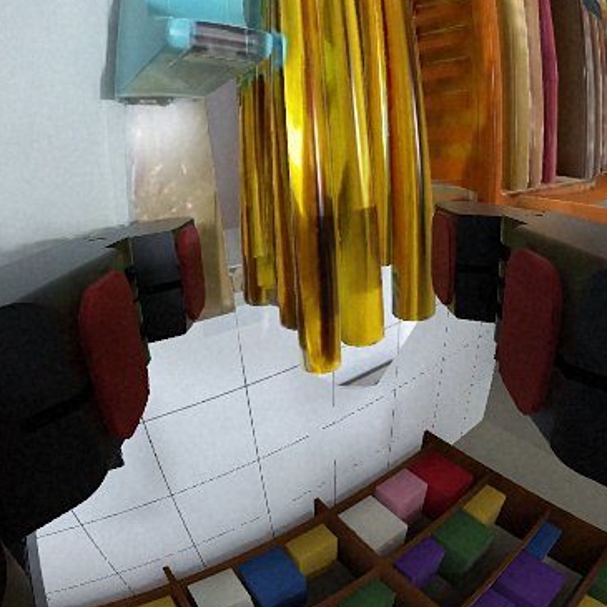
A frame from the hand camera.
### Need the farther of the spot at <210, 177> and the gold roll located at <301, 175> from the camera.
Measured from the camera, the farther of the spot at <210, 177> and the gold roll located at <301, 175> is the spot at <210, 177>.

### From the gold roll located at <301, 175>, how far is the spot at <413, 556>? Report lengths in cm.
The vector from the gold roll located at <301, 175> to the spot at <413, 556> has a length of 195.2 centimeters.

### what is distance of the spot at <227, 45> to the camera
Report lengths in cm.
From the look of it, the spot at <227, 45> is 11.9 centimeters from the camera.

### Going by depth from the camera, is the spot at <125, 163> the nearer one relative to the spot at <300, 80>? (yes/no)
No

